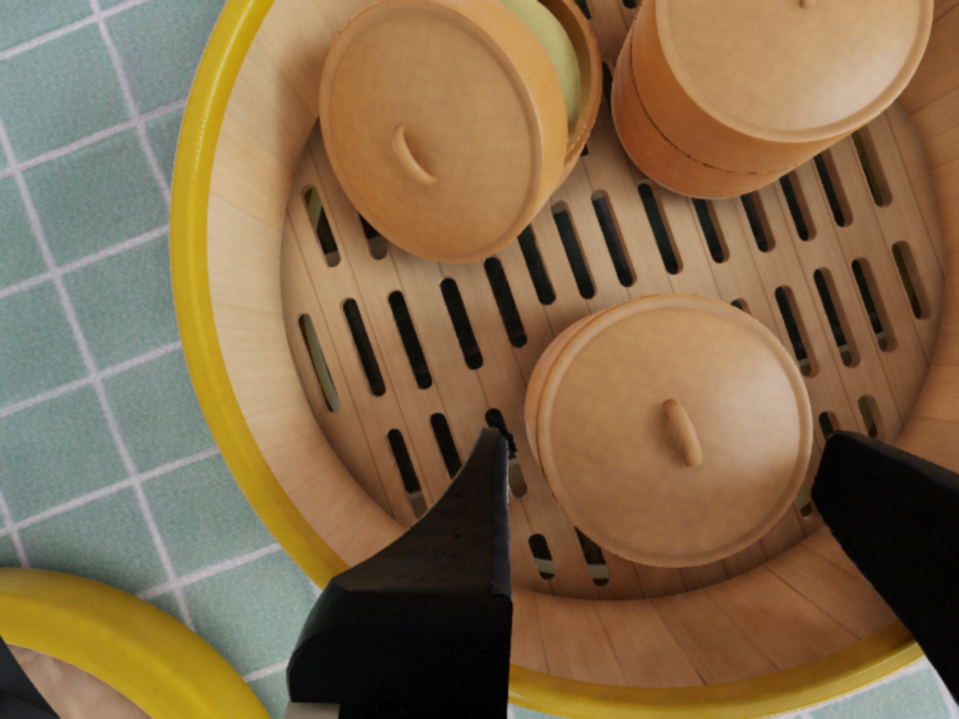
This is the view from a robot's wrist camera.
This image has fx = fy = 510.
Prompt: Gripper aimed at the small brown toy steamer at <648, 159>, within 50 mm?
Response: No

Prompt: Quick one: in the hand's frame, is the spot at pixel <955, 120> up or down from the tool line, and how far?
Response: 78 mm up

Prompt: Tell me how far the end effector's fingertips are from the spot at pixel <322, 387>.
Response: 106 mm

Prompt: From the wrist camera, does the spot at pixel <187, 400> show up left or right of the gripper?
Response: Left

Prompt: depth of the small brown toy steamer at <648, 159>
Response: 144 mm

Prompt: what's the side-to-side gap from the fingers to the spot at pixel <955, 120>
Response: 87 mm right

